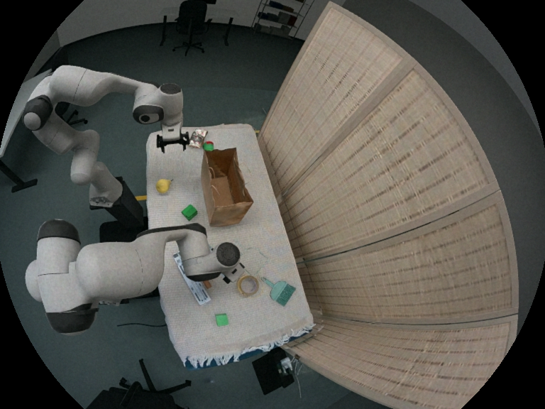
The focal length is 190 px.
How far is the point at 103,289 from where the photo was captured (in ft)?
0.639

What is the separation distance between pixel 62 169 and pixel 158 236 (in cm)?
232.7

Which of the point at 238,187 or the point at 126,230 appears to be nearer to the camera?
the point at 238,187

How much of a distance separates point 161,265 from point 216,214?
0.460 m

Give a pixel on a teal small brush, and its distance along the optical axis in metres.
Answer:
(277, 292), 0.922 metres

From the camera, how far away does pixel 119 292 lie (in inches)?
8.82

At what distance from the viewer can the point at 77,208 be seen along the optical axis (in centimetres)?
118.8

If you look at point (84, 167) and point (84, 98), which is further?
point (84, 167)

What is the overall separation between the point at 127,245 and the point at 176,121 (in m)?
0.471

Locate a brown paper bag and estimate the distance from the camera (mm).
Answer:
(223, 178), 1067 mm

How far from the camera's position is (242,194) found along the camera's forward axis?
0.861m

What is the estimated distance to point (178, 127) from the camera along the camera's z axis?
58.6 cm

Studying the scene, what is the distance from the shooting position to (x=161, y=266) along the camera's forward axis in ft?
1.087

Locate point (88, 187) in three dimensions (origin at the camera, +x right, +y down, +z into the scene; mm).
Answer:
(-1869, -176, 1300)

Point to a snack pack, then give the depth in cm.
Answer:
(201,133), 109.7 cm

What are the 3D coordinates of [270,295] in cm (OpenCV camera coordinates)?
(-1.3, 46.6, 91.2)

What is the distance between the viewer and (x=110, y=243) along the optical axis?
0.820ft

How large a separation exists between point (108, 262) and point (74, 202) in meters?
1.985

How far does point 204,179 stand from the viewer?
857 mm

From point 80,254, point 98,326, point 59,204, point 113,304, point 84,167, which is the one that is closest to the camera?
point 80,254
